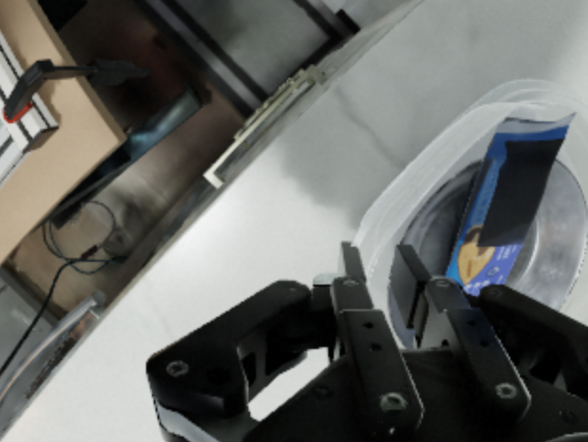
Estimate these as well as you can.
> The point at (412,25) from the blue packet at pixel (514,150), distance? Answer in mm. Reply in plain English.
The actual distance between the point at (412,25) and the blue packet at pixel (514,150) is close to 81 millimeters.
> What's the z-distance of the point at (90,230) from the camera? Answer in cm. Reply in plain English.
The depth of the point at (90,230) is 114.8 centimeters.
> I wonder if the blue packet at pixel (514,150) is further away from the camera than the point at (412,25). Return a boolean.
false
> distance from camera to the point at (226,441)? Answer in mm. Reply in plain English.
Measured from the camera, the point at (226,441) is 68 millimeters away.
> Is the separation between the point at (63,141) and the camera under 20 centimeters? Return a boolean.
false
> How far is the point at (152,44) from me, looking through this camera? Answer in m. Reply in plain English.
The z-distance from the camera to the point at (152,44) is 0.959 meters.
